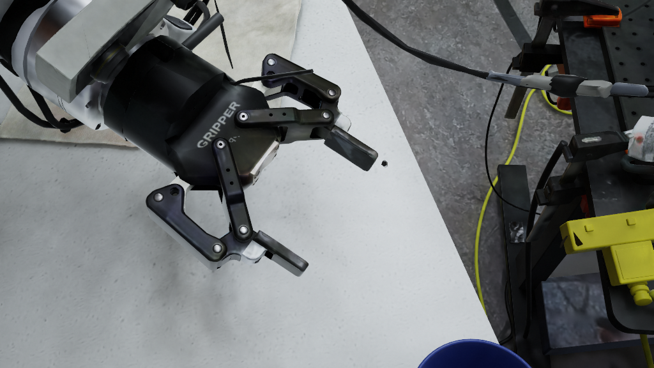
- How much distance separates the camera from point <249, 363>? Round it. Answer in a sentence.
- The camera's distance to point <249, 363> comes out to 42 cm.
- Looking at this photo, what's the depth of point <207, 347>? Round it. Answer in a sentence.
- The depth of point <207, 347> is 43 cm.
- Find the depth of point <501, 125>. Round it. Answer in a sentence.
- The depth of point <501, 125> is 157 cm.
